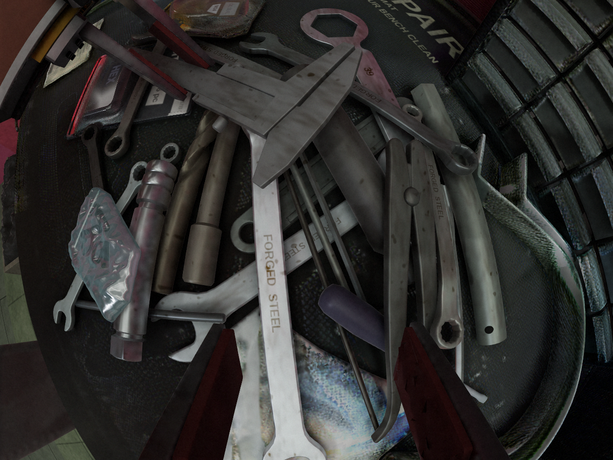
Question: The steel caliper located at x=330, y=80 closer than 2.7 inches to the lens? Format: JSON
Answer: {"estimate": false}

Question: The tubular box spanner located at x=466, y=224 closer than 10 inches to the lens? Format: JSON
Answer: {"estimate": true}

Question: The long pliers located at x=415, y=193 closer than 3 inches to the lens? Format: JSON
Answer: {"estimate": false}

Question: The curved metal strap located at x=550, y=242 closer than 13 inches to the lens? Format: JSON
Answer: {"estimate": true}

